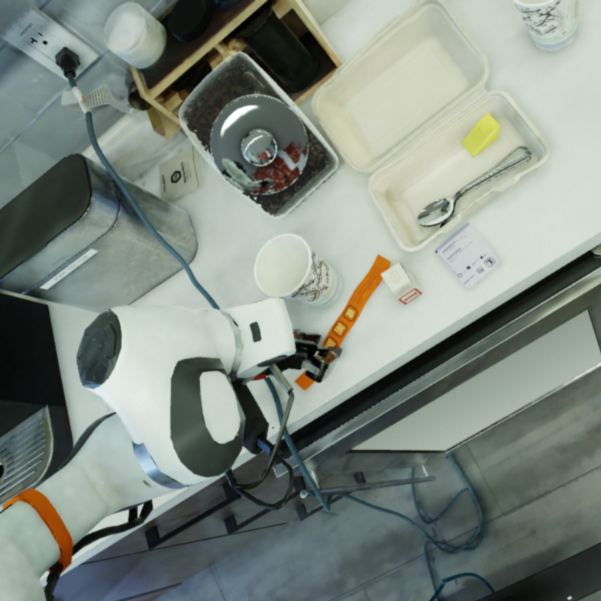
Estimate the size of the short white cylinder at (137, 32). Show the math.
Physical size ≈ 7.5 cm
Edge pixels: (118, 55), (152, 16)
Size in the image = sqrt((152 - 118)^2 + (55 - 16)^2) = 52 px
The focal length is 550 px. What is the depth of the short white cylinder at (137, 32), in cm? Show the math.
Depth = focal length * physical size / size in the image = 550 * 7.5 / 52 = 79.3 cm
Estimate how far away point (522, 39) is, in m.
0.78
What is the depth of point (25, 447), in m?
0.95
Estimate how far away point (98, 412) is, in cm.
95.8
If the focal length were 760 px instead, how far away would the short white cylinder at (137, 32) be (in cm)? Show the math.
Depth = focal length * physical size / size in the image = 760 * 7.5 / 52 = 109.6 cm
